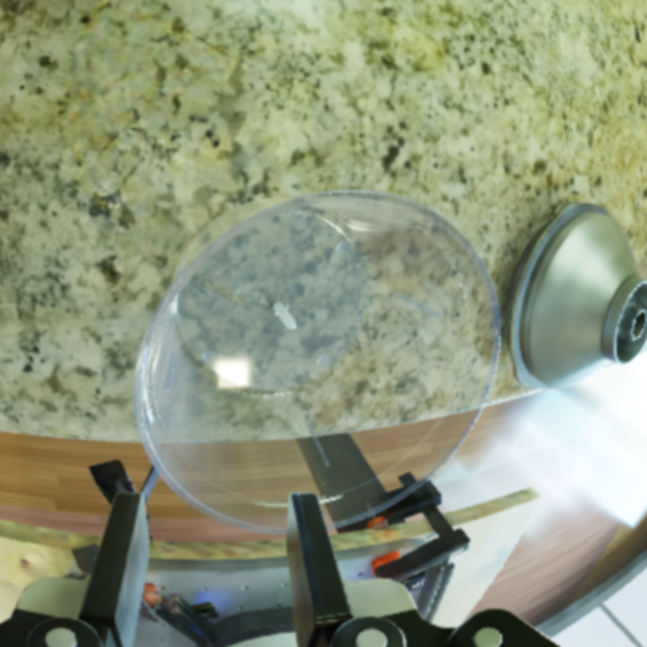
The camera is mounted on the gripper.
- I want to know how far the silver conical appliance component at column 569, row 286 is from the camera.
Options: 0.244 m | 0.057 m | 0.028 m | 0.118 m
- 0.244 m
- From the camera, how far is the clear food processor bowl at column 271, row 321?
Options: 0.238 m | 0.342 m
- 0.238 m
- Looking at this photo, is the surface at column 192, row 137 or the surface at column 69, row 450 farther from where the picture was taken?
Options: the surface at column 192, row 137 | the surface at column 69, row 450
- the surface at column 69, row 450
